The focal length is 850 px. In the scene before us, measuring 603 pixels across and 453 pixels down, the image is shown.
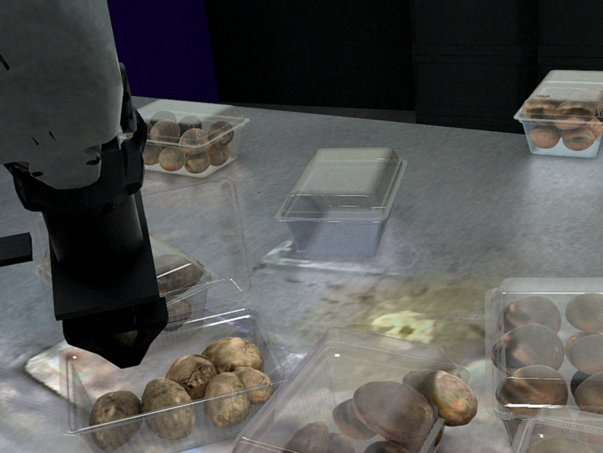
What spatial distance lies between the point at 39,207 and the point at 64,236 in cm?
2.5

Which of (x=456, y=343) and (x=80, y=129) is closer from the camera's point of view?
(x=80, y=129)

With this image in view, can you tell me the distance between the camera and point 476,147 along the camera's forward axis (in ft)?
3.698

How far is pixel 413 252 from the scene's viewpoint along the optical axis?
87.7 cm

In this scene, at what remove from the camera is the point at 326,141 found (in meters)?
1.208

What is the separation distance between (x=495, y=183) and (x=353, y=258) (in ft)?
0.776

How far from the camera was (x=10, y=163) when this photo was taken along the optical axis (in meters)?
0.457

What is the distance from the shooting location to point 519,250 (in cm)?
85.6

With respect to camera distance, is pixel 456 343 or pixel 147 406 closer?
pixel 147 406

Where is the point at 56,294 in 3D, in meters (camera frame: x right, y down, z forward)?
(-0.155, 0.043, 0.537)

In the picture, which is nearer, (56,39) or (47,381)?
(56,39)

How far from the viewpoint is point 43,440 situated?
26.02 inches

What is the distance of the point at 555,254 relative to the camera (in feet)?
2.760

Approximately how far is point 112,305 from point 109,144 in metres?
0.115

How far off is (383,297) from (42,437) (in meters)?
0.326

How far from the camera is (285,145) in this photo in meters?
1.213

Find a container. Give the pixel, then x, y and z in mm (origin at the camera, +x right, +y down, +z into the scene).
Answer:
(555, 124), at (308, -124, 1037)

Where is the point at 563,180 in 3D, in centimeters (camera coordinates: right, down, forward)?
(30.8, -5.4, 99.9)
